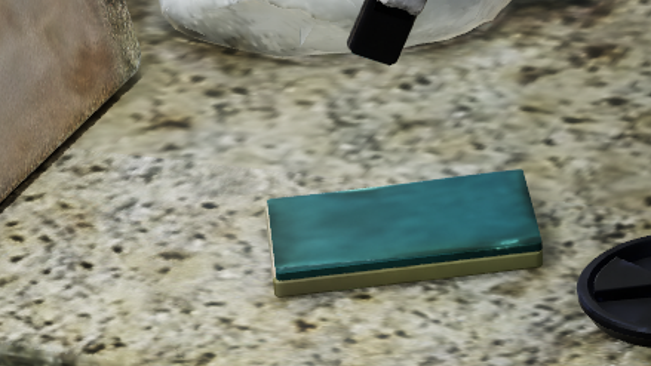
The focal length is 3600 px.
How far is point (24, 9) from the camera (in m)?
1.705
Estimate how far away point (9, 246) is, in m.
1.643
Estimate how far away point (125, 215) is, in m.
1.660
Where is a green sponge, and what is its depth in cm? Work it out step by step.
Pixel: (473, 243)
Opposite edges: (268, 248), (535, 217)
Size in pixels = √((535 - 268)² + (248 - 217)²) = 269 px
Physical size ≈ 11.9 cm
Distance from the camera = focal length · physical size / size in pixels = 3600 · 11.9 / 269 = 159.3 cm
